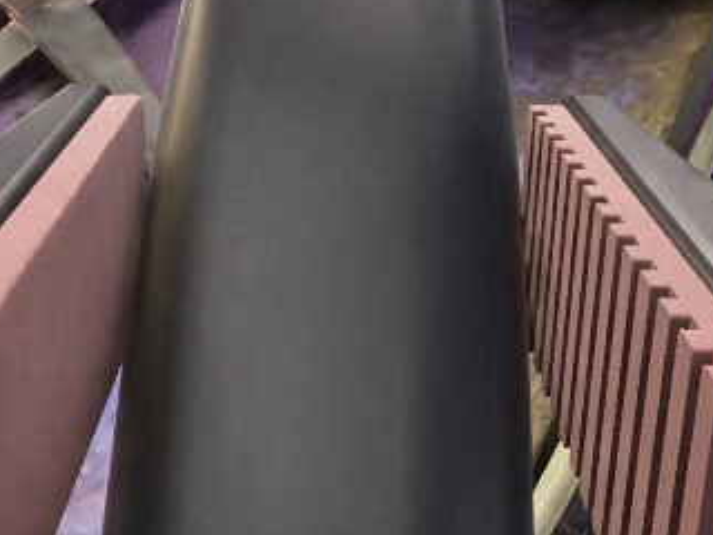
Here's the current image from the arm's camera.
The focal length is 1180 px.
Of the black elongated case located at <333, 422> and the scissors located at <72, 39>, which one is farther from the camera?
the scissors

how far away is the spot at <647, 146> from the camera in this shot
about 89 mm

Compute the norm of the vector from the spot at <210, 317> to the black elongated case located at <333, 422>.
about 14 mm

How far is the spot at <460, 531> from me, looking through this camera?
about 81 mm

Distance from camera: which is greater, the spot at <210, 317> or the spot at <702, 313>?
the spot at <210, 317>

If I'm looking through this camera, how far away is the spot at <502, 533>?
about 83 mm

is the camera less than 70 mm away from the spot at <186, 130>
no

